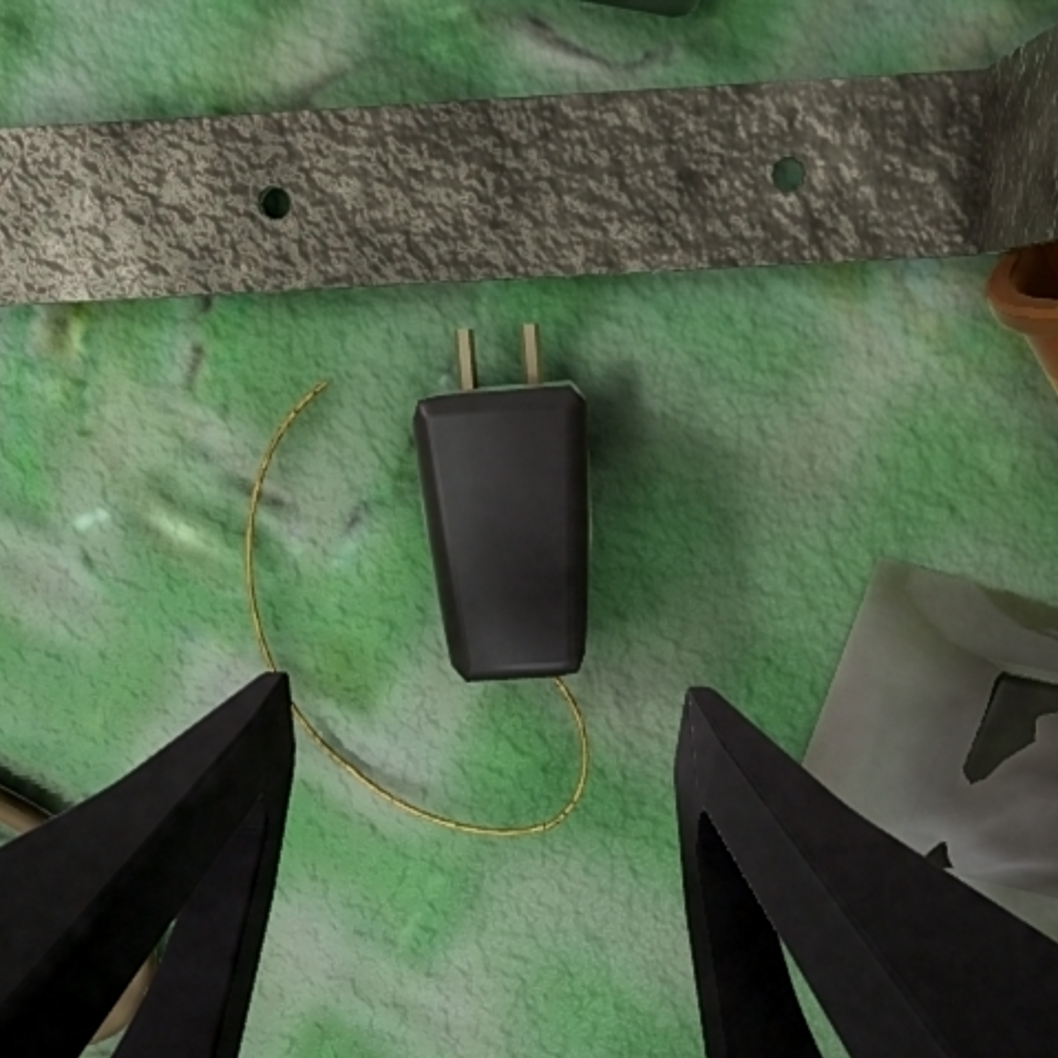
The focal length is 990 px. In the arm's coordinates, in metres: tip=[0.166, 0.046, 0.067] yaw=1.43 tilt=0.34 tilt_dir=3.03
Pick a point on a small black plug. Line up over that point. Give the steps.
Small black plug: pixel (531, 551)
Going straight down, the gripper lands at: (491, 650)
Gap right in the image ~ 0.005 m
Gap up in the image ~ 0.016 m
Image right, in the arm's axes = (cos(yaw), sin(yaw)) = (cos(1.43), sin(1.43)) = (0.140, 0.990)
Image up, in the arm's axes = (-sin(yaw), cos(yaw)) = (-0.990, 0.140)
Move = gap right * image right + gap up * image up = 0.005 * (0.140, 0.990) + 0.016 * (-0.990, 0.140) = (-0.015, 0.007) m
New position = tip + move = (0.166, 0.046) + (-0.015, 0.007) = (0.151, 0.053) m
Length of the move = sqrt((-0.015)**2 + 0.007**2) = 0.017 m
Lined up before the move (within 0.02 m)? 0.017 < 0.02, so yes
